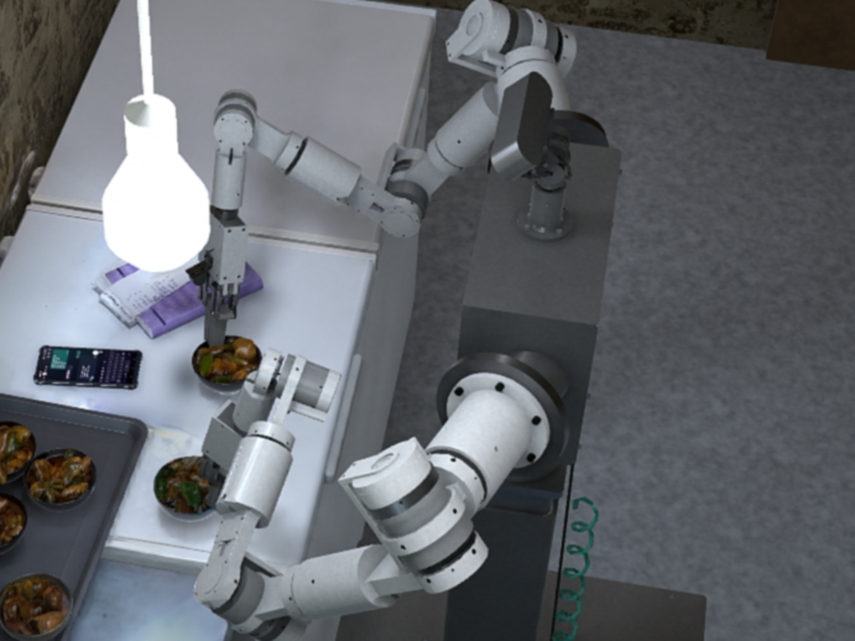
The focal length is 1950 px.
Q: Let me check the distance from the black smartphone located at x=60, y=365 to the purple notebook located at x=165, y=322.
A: Roughly 0.18 metres
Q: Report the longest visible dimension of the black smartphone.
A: Roughly 0.16 metres
